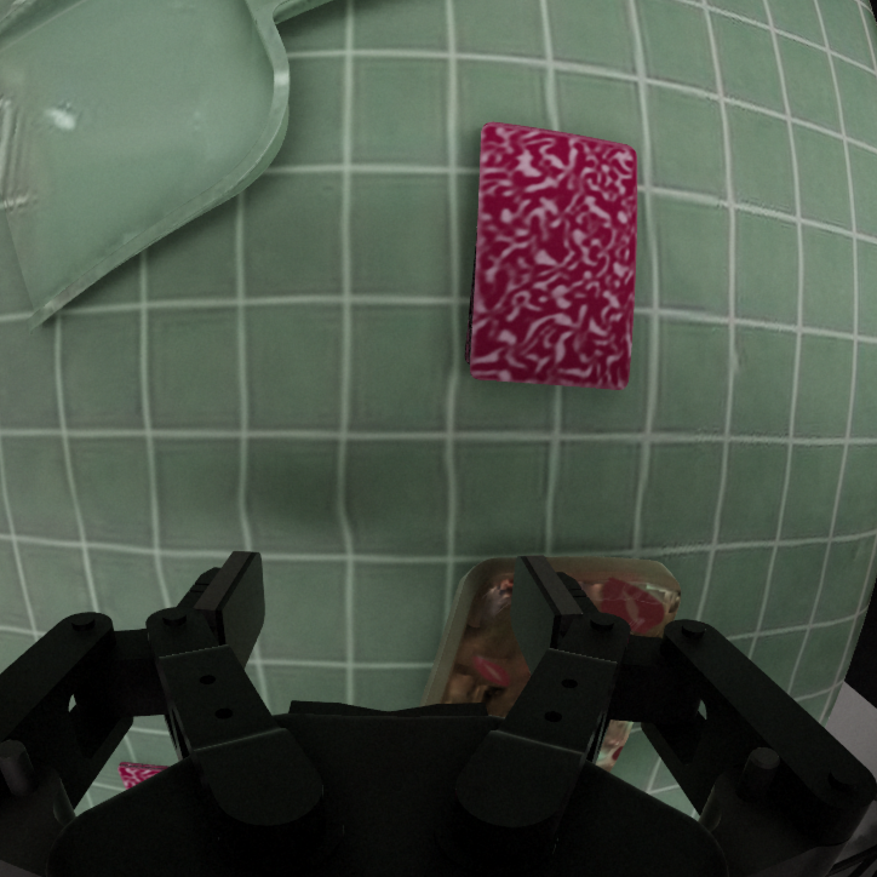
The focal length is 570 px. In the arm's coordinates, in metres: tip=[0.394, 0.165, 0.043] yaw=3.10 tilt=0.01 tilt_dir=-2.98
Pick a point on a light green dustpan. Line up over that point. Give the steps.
Light green dustpan: at (67, 78)
Where the gripper would land: (386, 517)
Offset right in the picture ≈ -0.134 m
Offset up in the picture ≈ 0.178 m
Picture right, in the arm's axes = (cos(yaw), sin(yaw)) = (cos(3.10), sin(3.10)) = (-0.999, 0.042)
Picture up, in the arm's axes = (-sin(yaw), cos(yaw)) = (-0.042, -0.999)
Move = offset right * picture right + offset up * picture up = -0.134 * (-0.999, 0.042) + 0.178 * (-0.042, -0.999) = (0.126, -0.183) m
Target = tip + move = (0.394, 0.165) + (0.126, -0.183) = (0.520, -0.018) m
Length of the move = sqrt(0.126^2 + (-0.183)^2) = 0.222 m
Lined up to begin with (within 0.02 m)? 0.222 >= 0.02, so no
